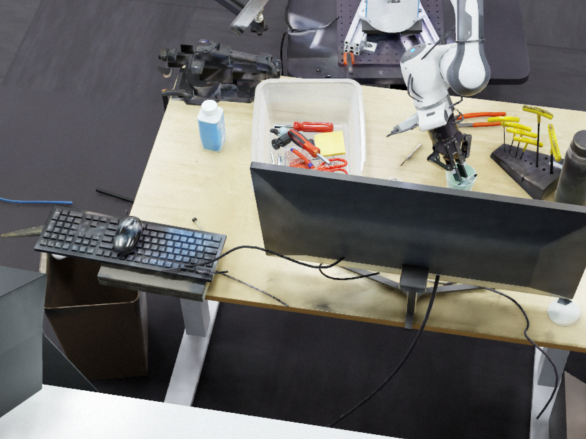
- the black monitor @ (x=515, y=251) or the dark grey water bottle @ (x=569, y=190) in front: the black monitor
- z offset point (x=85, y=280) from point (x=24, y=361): 1.08 metres
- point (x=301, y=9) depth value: 3.37 metres
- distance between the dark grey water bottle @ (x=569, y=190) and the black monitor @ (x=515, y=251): 0.50 metres
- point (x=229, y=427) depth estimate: 2.52 metres
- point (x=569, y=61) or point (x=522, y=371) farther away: point (x=569, y=61)
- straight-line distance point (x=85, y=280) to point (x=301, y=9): 1.04 metres
